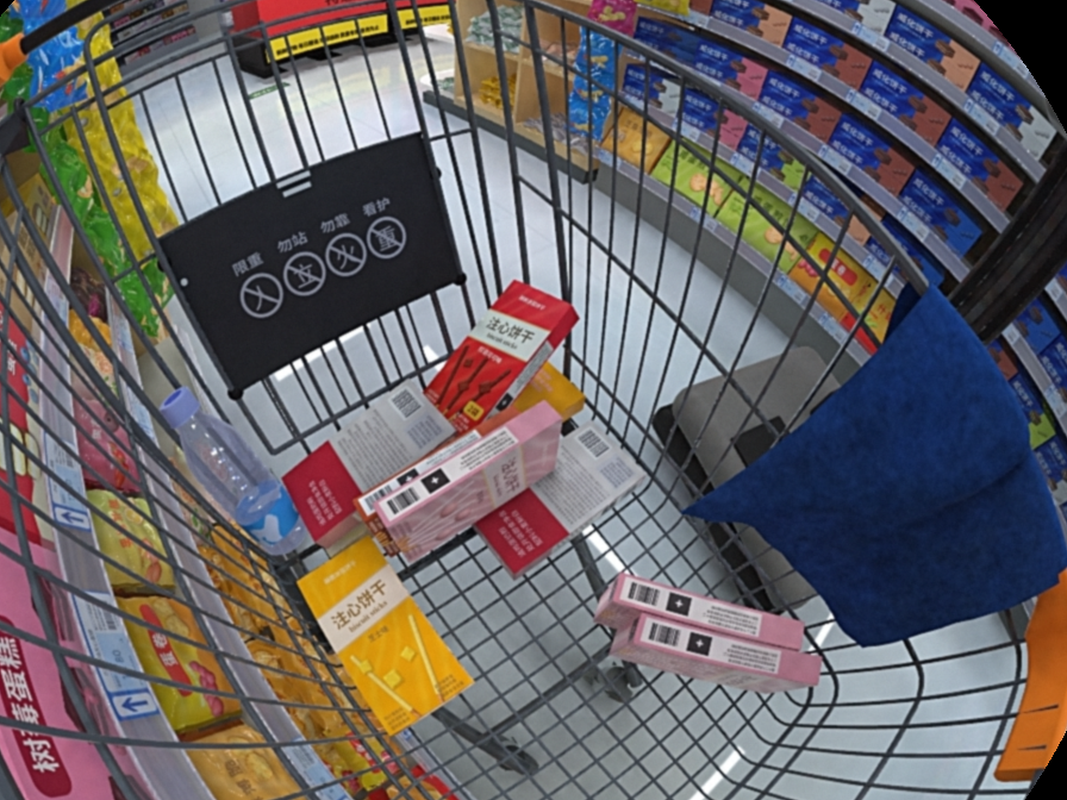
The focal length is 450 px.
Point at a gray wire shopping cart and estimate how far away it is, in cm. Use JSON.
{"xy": [294, 294], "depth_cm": 32.4}
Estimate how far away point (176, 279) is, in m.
0.262
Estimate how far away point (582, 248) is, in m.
1.250
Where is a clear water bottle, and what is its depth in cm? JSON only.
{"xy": [234, 475], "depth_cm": 31.2}
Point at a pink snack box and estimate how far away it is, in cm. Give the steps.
Position in the image: (487, 467)
Endpoints: (389, 534), (560, 427)
Apparent size = sqrt((560 - 389)^2 + (534 - 427)^2) = 202 px
Actual size: about 15.4 cm
Depth = focal length * actual size / apparent size = 450 * 15.4 / 202 = 34.3 cm
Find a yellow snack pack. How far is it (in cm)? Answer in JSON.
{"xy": [374, 651], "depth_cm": 31.7}
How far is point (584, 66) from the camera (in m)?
1.021
